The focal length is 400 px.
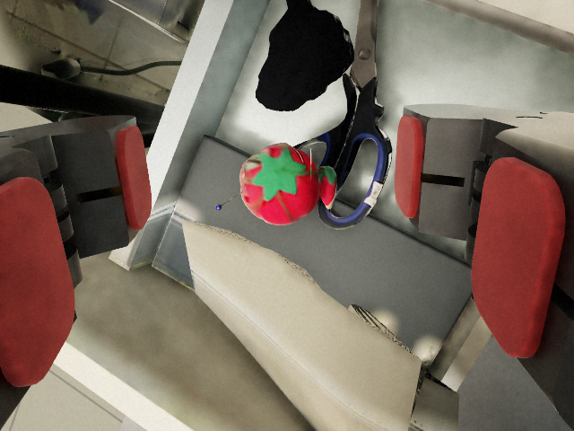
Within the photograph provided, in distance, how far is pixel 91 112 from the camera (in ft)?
1.18

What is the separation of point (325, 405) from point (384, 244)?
10.3 cm

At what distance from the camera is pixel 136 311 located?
245 mm

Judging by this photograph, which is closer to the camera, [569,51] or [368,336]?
[569,51]

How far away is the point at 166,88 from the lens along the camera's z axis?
3.153ft

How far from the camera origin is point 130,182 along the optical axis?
0.13 metres

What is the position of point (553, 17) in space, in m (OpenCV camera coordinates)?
(0.080, -0.060, 0.120)

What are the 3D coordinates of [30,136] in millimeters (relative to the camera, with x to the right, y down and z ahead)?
(-64, -20, 99)

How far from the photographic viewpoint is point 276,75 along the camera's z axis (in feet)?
0.84

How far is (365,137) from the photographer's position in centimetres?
25.5

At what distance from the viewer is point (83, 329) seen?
0.691 ft

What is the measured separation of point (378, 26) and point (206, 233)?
17.8 centimetres

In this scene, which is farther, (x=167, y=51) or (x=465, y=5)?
(x=167, y=51)

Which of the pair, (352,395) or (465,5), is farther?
(352,395)

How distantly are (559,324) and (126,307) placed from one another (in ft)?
0.76

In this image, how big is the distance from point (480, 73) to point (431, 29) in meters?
0.04

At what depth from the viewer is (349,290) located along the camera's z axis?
0.26 m
